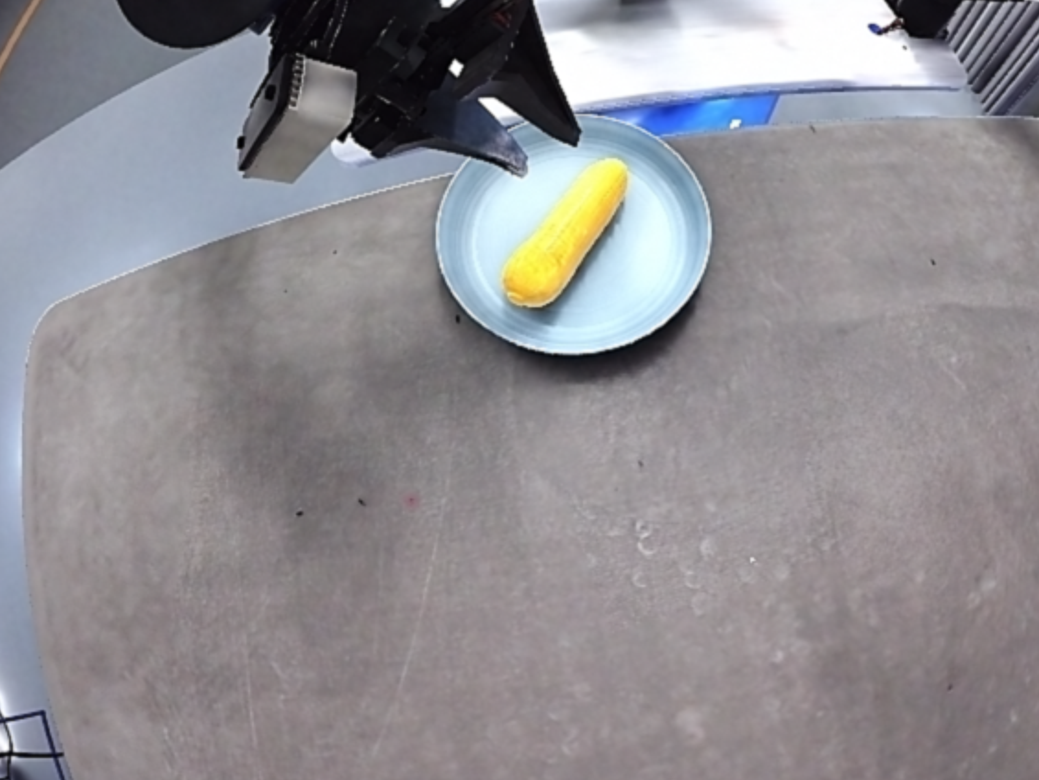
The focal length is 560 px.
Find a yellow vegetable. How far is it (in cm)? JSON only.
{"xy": [534, 263], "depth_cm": 35.8}
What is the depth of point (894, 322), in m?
0.39
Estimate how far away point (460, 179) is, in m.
0.40
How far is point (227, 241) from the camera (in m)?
0.42
